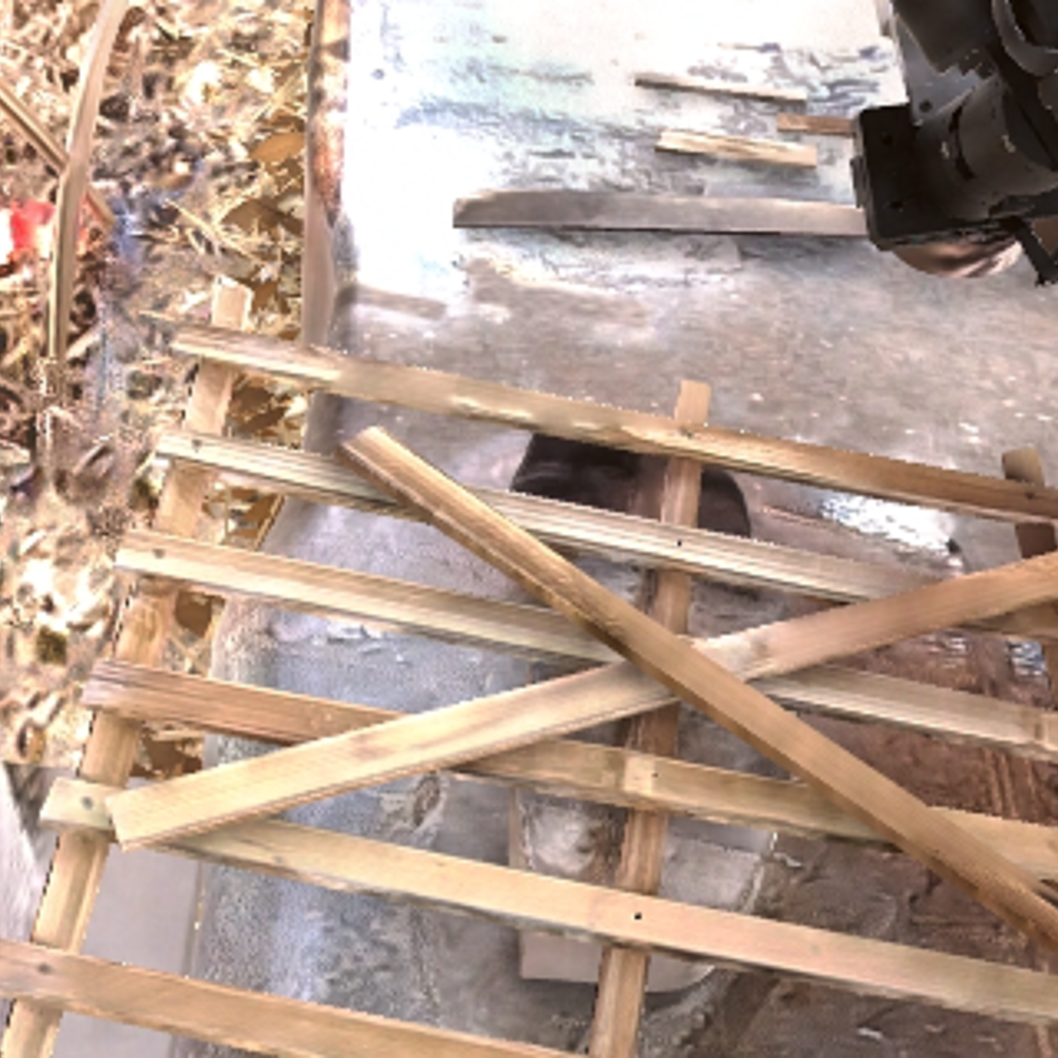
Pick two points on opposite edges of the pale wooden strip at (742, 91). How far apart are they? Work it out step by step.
Actual span ≈ 12.5 cm
Endpoints: (635, 78), (806, 99)
Apparent span = √((806 - 635)² + (99 - 78)²) = 172 px
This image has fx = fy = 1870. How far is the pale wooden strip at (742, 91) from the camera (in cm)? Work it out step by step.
Distance from the camera = focal length · actual span / apparent span = 1870 · 12.5 / 172 = 135.9 cm
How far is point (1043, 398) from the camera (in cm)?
115.5
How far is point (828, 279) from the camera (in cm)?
122.6
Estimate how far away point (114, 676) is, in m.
0.856
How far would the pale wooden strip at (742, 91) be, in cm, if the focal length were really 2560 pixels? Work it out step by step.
Distance from the camera = focal length · actual span / apparent span = 2560 · 12.5 / 172 = 186.0 cm
